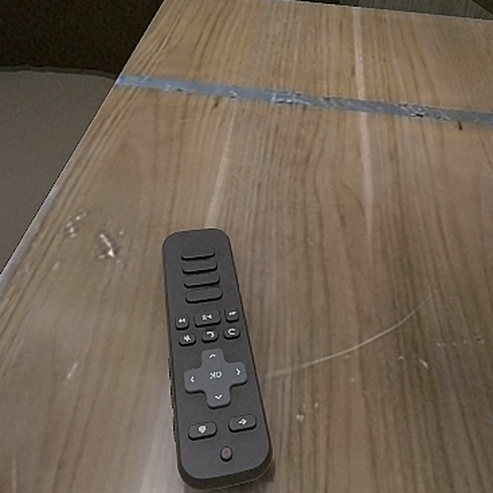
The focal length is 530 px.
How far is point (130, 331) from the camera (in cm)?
28.1
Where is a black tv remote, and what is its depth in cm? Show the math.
Position in the image: (207, 289)
Endpoints: (168, 363), (253, 353)
Apparent span = √((253 - 168)² + (363 - 353)²) = 86 px
Physical span ≈ 4.1 cm
Depth = focal length · physical span / apparent span = 530 · 4.1 / 86 = 25.3 cm
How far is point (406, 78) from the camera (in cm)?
50.6
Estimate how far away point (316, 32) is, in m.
0.57
